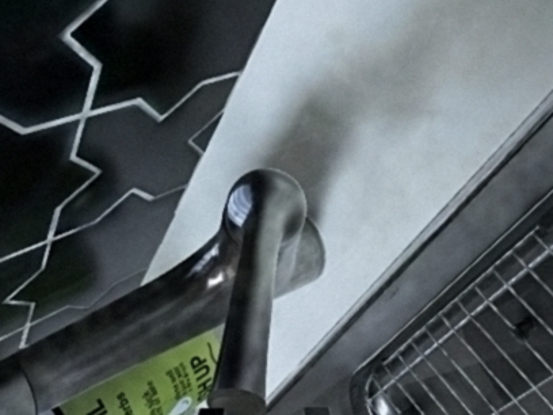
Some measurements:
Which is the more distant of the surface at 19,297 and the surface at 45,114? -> the surface at 19,297
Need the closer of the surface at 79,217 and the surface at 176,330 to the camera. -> the surface at 176,330
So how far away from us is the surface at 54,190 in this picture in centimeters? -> ~34.0 centimetres
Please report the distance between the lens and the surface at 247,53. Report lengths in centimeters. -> ~35.9 centimetres
